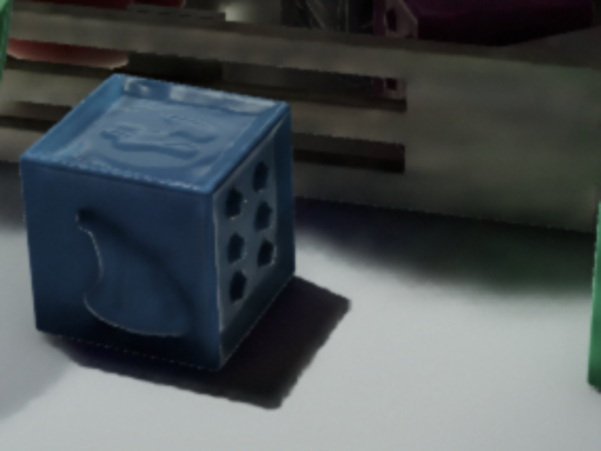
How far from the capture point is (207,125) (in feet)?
1.600

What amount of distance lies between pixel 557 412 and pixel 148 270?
109 mm

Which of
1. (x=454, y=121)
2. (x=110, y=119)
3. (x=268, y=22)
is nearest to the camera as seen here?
(x=110, y=119)

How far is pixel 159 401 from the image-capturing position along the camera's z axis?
1.532ft

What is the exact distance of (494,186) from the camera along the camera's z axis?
21.17 inches

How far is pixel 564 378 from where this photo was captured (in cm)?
47.4

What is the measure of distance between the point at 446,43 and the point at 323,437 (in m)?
0.133

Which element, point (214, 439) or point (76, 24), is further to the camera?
point (76, 24)

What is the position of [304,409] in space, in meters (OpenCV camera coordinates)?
(0.001, 0.046, 0.463)

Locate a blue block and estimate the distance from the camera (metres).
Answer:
(186,222), 0.461 metres

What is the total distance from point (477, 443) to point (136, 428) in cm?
8.4

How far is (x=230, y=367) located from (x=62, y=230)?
0.056 meters

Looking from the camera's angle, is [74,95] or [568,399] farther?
[74,95]

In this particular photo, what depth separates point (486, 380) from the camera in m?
0.473

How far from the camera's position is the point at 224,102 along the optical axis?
0.497m

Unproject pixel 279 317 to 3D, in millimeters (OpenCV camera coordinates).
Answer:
(-6, 25, 501)

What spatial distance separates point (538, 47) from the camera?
0.526m

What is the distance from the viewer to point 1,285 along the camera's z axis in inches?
20.35
